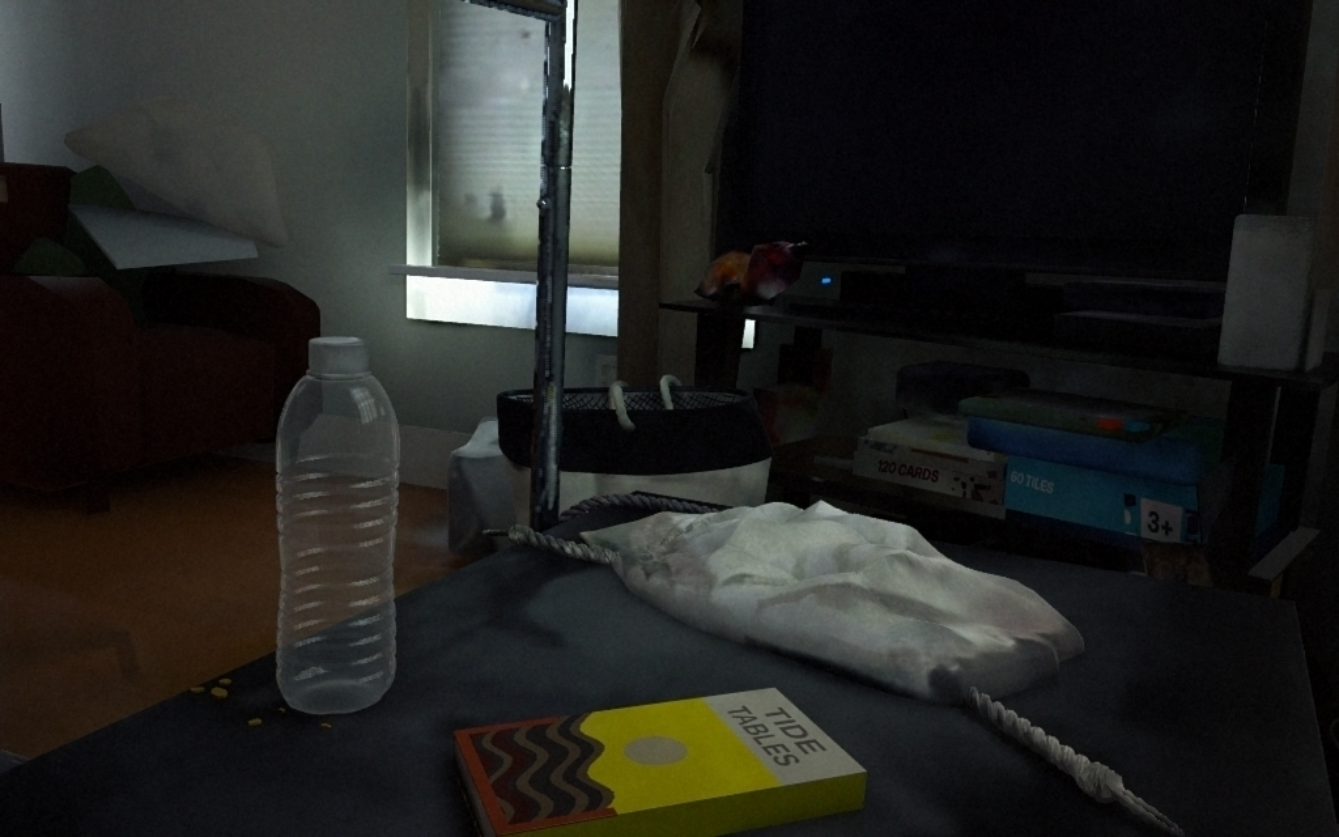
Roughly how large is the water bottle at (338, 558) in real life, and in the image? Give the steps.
True span ≈ 17.4 cm
Edges: (338, 379), (338, 713)
Span in the image = 713 − 379 = 334 px
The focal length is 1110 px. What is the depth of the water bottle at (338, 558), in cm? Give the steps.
Distance from the camera = focal length × true span / span in the image = 1110 × 17.4 / 334 = 57.8 cm
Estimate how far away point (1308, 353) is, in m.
1.433
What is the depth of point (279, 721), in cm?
56.9
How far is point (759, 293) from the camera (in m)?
1.926
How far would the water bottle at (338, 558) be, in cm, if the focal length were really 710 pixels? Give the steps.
Distance from the camera = focal length × true span / span in the image = 710 × 17.4 / 334 = 37.0 cm
